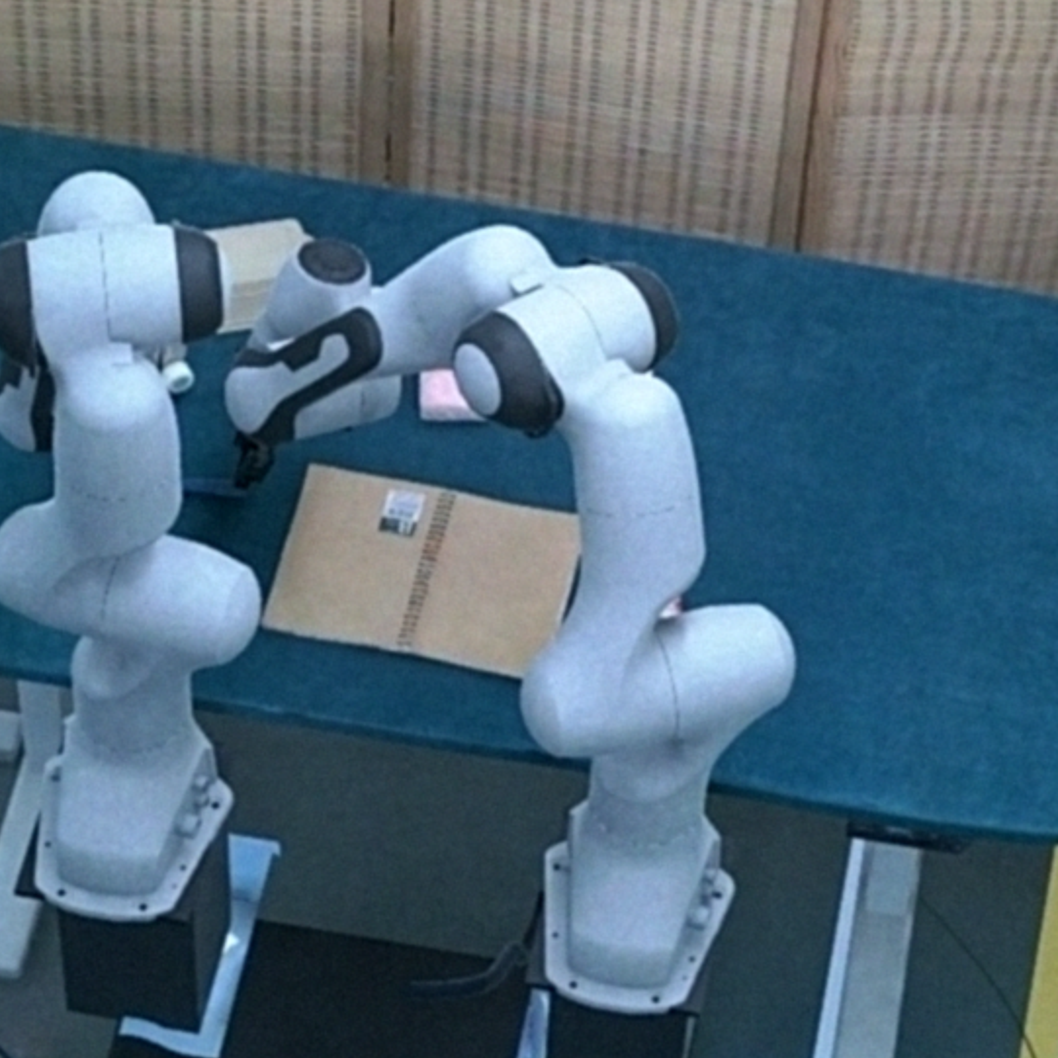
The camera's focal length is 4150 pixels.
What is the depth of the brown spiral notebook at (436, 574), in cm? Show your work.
Actual span ~ 29.6 cm
Opposite edges: (285, 545), (567, 599)
Span in pixels = sqrt((567 - 285)**2 + (599 - 545)**2) = 287 px
Depth = focal length * actual span / span in pixels = 4150 * 29.6 / 287 = 428.0 cm
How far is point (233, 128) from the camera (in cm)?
494.7
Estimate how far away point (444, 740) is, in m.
4.15
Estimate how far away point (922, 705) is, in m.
4.22
